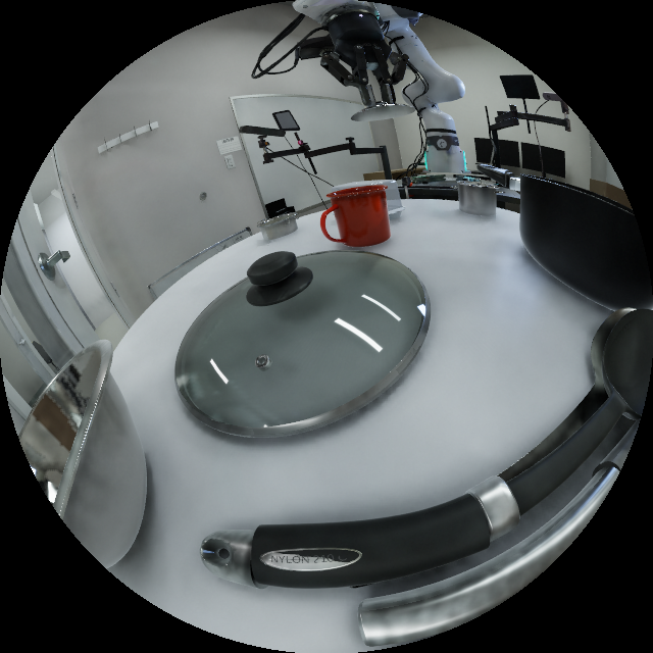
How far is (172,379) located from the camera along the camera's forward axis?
0.580ft

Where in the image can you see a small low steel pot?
[272,227]

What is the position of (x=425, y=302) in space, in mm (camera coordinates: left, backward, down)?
(-75, -158, -18)

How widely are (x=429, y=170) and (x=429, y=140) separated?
0.121m

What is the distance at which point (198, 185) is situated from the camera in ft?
3.926

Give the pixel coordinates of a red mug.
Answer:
(362,206)

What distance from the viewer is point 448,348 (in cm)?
13.7

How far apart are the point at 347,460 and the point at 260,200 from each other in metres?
1.912

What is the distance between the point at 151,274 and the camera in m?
1.191

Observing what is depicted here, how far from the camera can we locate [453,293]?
18.1 cm

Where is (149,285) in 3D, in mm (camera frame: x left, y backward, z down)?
(1215, -1200, -284)

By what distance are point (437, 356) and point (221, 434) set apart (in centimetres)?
14.9

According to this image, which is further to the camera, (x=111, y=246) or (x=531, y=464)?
(x=111, y=246)

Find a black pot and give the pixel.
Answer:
(569, 253)

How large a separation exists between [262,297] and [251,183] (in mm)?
1793

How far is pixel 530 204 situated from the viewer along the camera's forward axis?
0.498 feet

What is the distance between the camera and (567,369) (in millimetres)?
88

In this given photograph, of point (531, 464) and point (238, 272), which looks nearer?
point (531, 464)

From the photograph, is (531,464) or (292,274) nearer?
(531,464)

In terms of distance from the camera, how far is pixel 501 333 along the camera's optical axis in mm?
132
